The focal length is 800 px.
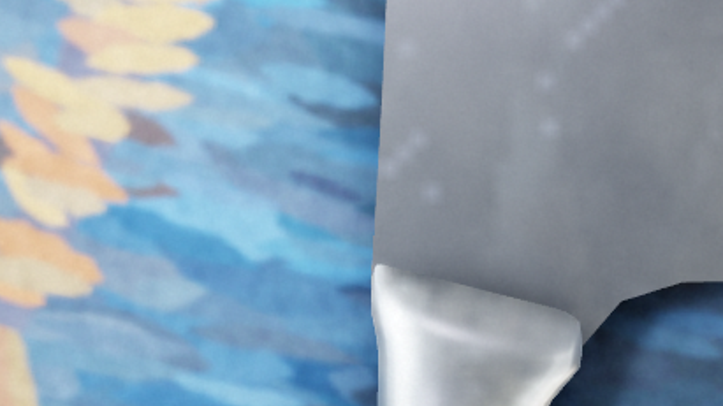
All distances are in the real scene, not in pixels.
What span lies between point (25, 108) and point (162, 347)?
0.123ft

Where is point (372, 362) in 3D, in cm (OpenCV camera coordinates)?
(0.2, 2.2, 11.1)

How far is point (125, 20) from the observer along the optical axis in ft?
0.371

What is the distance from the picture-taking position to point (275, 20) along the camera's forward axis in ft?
0.364

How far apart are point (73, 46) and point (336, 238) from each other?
0.044 meters

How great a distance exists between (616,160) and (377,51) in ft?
0.116

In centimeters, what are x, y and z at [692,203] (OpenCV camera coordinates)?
(4.2, 0.0, 9.8)

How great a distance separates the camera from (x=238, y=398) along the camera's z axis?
0.370ft

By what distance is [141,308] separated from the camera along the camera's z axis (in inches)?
4.49

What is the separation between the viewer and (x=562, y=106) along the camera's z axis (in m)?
0.100

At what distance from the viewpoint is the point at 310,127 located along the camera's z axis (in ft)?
0.363

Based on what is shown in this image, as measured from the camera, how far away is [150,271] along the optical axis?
114mm

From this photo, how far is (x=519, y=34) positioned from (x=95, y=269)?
0.065 m

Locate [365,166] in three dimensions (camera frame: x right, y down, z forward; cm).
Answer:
(0.1, -0.5, 11.0)

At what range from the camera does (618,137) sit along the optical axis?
99 millimetres

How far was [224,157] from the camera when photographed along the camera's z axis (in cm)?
11.2

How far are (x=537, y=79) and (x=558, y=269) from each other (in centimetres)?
2.4
